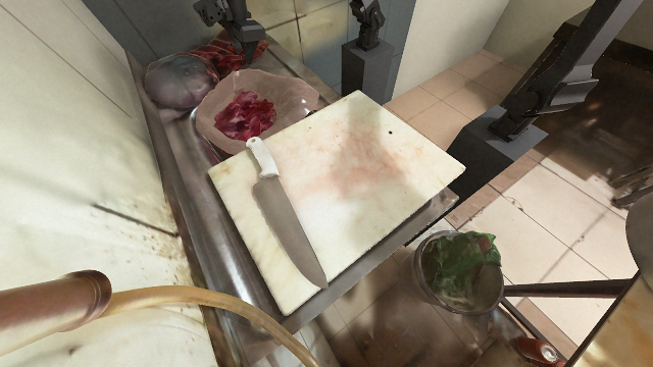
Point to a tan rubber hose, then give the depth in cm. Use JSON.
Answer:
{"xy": [134, 301], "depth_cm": 17.7}

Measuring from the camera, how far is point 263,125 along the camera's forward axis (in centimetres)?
65.1

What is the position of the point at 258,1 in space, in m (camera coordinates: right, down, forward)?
(-0.284, -0.763, 0.844)

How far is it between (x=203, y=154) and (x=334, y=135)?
361mm

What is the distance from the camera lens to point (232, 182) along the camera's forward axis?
1.552 ft

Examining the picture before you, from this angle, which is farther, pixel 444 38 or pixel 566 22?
pixel 444 38

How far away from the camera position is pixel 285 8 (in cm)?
91.6

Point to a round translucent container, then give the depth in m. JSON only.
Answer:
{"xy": [438, 258], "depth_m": 0.855}

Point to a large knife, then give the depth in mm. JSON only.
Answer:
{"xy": [306, 265], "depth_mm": 368}

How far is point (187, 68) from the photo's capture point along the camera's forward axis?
615mm

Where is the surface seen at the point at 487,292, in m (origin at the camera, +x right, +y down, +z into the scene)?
(0.652, 0.441, 0.817)

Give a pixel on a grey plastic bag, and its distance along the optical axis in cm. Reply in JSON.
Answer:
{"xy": [178, 76], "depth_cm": 60.5}

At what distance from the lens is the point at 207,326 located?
0.957ft

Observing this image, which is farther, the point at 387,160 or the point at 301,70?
the point at 301,70

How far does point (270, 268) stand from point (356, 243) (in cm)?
16.7

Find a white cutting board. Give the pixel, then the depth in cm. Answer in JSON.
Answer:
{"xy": [348, 152], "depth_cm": 49.6}

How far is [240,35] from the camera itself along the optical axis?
439 mm

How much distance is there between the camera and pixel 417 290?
0.927 meters

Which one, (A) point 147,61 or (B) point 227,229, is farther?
(A) point 147,61

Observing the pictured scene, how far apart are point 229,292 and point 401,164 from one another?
44.0 centimetres

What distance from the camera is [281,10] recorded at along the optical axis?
35.91 inches

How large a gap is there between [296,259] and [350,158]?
0.844 feet

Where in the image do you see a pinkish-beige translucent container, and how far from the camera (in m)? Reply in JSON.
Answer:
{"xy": [269, 87], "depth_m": 0.673}
